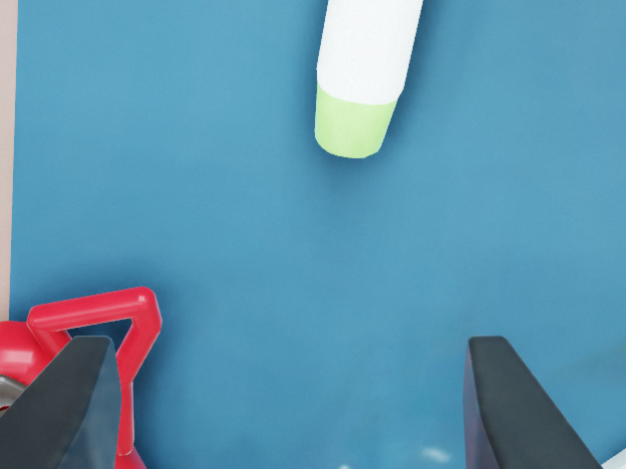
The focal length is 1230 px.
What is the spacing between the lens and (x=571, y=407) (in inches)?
8.17

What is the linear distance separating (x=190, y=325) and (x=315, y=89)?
0.160 ft

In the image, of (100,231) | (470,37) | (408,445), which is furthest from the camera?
(408,445)

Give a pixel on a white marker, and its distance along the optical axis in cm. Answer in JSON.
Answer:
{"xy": [372, 61], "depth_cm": 15.2}

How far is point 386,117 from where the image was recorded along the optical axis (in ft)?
0.524

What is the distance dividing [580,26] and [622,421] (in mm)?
78

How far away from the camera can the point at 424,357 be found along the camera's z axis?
201 mm

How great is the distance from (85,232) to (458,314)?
0.060 m

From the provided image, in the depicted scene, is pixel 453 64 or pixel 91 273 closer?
pixel 453 64

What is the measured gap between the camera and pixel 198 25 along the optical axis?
16.4 centimetres

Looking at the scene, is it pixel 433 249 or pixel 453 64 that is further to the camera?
pixel 433 249

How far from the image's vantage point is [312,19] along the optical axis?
16.3cm

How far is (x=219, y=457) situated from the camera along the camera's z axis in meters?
0.217

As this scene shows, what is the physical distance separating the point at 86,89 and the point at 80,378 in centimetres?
5.8

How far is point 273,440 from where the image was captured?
21.4 centimetres

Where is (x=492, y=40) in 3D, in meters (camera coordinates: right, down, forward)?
(0.024, -0.026, 0.164)

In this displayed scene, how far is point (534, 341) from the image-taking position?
0.198 metres

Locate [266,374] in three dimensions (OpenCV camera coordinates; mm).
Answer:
(-8, 23, 204)
